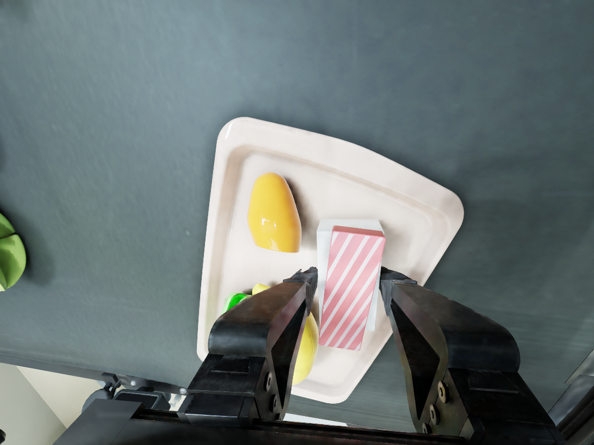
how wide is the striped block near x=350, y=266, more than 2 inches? no
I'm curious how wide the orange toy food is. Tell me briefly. Around 1.1 inches, I'd say.
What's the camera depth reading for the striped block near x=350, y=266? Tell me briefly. Roughly 4.3 inches from the viewpoint.
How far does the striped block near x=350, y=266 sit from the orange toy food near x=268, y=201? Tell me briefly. approx 2.2 inches
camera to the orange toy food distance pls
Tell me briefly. The camera is 4.6 inches from the orange toy food.
